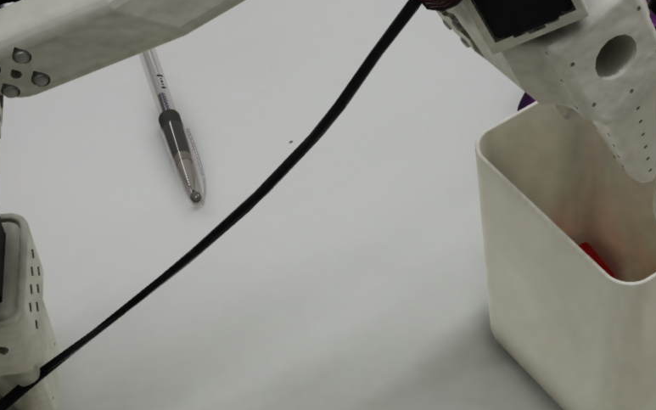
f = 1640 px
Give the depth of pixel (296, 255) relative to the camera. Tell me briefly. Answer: Roughly 28.1 inches from the viewpoint.
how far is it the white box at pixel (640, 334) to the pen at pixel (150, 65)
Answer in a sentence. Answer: I'd say 12.0 inches.
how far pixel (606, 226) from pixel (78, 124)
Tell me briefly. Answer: Around 10.3 inches, point to point.
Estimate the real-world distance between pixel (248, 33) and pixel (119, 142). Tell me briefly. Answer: About 3.6 inches apart.
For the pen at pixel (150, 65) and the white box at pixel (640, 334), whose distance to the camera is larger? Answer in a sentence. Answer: The pen is deeper.
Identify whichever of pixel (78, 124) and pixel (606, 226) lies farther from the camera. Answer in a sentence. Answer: The more distant is pixel (78, 124).
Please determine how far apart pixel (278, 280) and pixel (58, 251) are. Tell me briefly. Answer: 3.9 inches or so.
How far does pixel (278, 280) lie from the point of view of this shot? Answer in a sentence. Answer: The depth is 27.7 inches.
